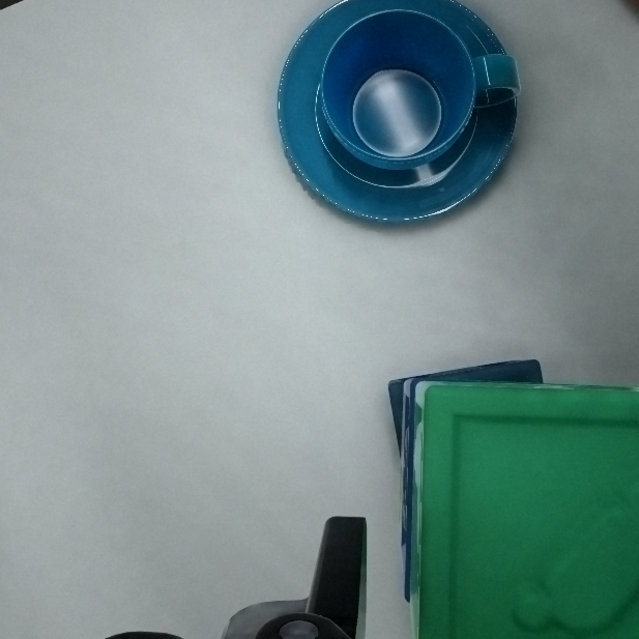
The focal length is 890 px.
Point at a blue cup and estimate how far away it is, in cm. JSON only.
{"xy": [389, 98], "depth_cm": 36.8}
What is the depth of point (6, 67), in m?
0.383
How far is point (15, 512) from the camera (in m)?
0.369
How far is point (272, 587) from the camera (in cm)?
36.2
